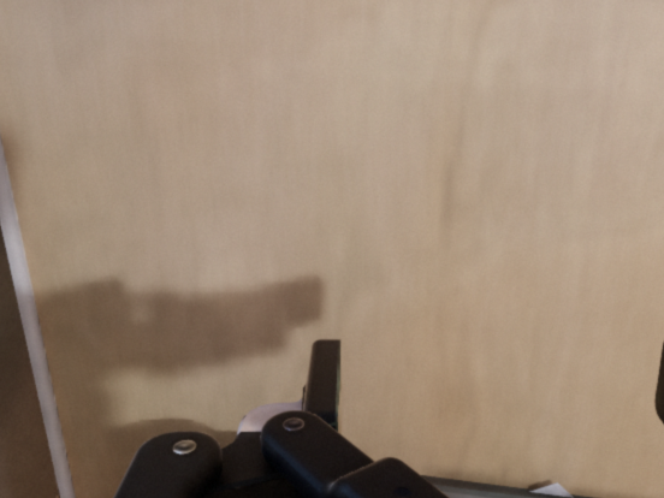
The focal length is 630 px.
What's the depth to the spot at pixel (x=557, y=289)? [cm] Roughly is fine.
Approx. 28 cm
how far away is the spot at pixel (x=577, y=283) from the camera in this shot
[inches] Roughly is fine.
Approx. 11 in
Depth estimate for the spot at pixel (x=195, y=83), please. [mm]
Approx. 246 mm
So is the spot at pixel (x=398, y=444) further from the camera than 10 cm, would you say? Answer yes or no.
Yes
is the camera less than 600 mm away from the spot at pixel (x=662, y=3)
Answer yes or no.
Yes
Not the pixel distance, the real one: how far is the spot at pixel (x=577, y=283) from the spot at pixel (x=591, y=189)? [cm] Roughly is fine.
Approx. 4 cm
